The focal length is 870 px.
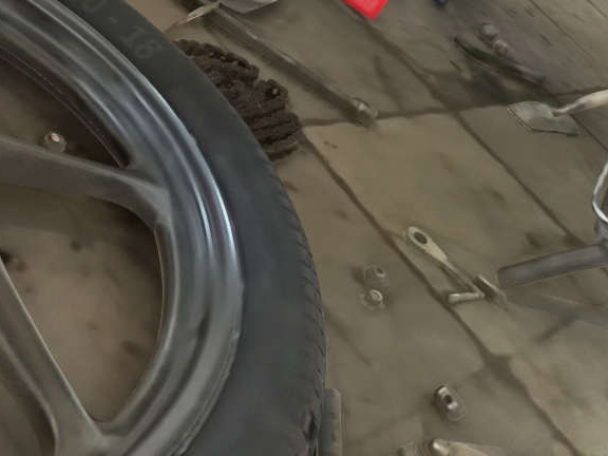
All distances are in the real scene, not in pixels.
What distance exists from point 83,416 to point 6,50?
0.305 m

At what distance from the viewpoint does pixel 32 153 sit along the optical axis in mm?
519

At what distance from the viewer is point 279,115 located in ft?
2.577

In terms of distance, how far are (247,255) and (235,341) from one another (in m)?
0.068

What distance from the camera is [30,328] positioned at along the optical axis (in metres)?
0.445

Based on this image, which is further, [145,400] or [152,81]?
[152,81]

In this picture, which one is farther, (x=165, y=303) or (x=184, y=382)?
(x=165, y=303)

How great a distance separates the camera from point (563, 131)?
3.794 feet

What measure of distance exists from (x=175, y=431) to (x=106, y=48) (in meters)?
0.307

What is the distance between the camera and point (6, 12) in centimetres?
61.0

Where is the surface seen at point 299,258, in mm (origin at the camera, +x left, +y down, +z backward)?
(3, 19, -537)

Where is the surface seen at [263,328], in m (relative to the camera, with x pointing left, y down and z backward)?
(0.023, 0.056, -0.483)

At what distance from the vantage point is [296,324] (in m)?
0.492

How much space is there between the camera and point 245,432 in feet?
1.381

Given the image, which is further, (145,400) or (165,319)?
(165,319)

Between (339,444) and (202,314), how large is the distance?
5.04 inches

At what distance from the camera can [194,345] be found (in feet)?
1.544
